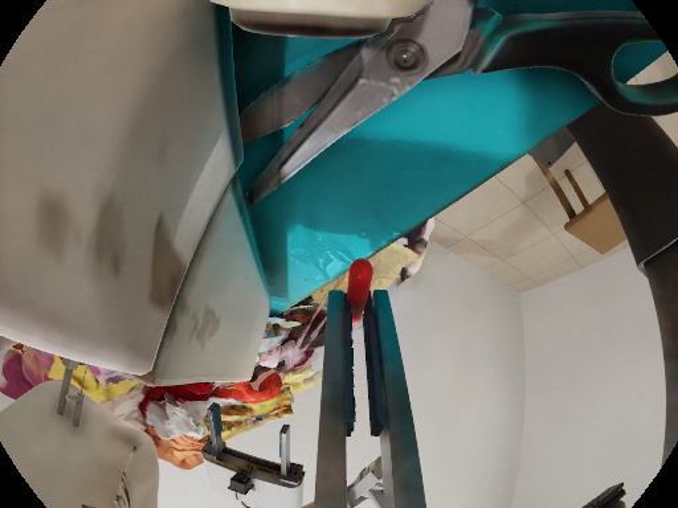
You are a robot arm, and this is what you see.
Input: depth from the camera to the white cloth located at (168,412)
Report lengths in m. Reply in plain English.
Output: Measured from the camera, the white cloth located at (168,412) is 0.462 metres away.
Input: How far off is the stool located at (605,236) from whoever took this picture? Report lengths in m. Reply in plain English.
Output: The estimated depth of the stool located at (605,236) from the camera is 0.607 metres.
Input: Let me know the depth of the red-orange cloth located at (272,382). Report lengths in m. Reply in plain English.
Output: The red-orange cloth located at (272,382) appears at a camera distance of 0.616 metres.
